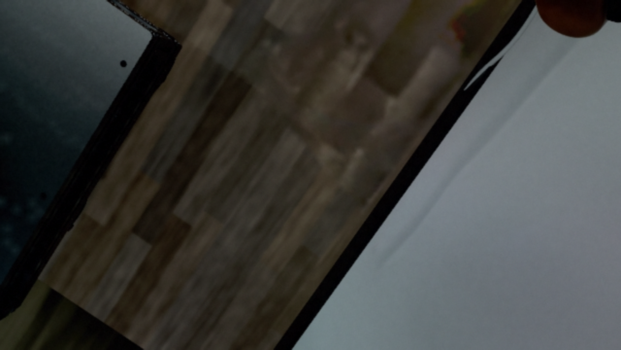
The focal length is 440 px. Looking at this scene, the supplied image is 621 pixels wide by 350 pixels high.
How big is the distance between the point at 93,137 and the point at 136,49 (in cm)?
15.0

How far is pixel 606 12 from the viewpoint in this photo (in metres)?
0.094

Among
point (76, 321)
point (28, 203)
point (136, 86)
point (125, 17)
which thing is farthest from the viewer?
point (76, 321)

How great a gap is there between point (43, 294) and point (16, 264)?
0.521 m

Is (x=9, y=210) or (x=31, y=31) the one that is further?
(x=9, y=210)

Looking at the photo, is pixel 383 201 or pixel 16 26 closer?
pixel 16 26

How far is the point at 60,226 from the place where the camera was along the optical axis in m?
0.777

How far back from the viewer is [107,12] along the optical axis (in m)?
0.621

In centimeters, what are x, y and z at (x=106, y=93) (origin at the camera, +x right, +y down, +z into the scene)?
(-29.8, -11.8, 64.1)

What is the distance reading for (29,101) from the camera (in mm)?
646

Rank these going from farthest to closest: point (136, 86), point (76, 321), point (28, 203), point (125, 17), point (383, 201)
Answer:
point (76, 321)
point (383, 201)
point (136, 86)
point (28, 203)
point (125, 17)

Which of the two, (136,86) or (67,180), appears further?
(136,86)

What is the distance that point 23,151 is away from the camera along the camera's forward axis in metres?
0.659

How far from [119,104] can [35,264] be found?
358 millimetres

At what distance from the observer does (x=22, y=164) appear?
663mm

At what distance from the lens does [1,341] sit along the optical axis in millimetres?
1172

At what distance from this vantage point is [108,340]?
116.2cm

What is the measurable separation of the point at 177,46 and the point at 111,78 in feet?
0.464

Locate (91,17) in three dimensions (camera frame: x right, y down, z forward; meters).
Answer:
(-0.311, -0.224, 0.623)

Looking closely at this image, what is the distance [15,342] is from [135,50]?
0.987 metres

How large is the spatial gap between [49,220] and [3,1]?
33.0cm

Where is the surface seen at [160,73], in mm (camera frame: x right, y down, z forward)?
(-254, -172, 745)

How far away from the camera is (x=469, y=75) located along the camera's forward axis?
1.016 meters
